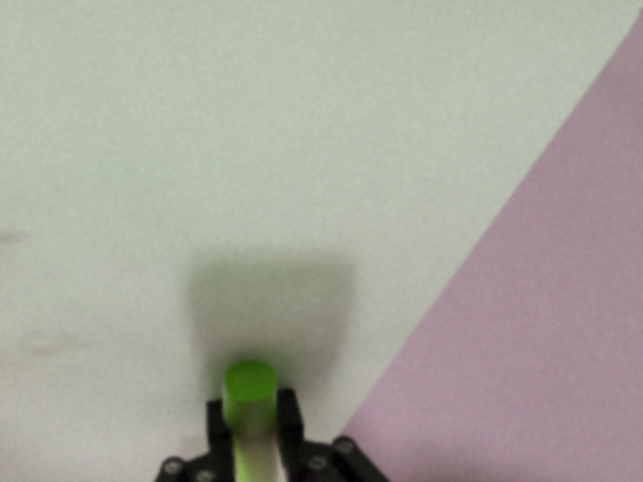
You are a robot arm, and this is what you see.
Out of the spot at (232, 385) and the spot at (261, 460), closest to the camera is the spot at (232, 385).
From the camera's viewpoint, the farther of the spot at (200, 476) and the spot at (273, 447) is the spot at (273, 447).
The camera is separated from the spot at (304, 456) by 14.8 cm.
The spot at (238, 418) lies at roughly 14.4 cm from the camera.
The estimated depth of the spot at (265, 399) from the camera is 13.8 cm.
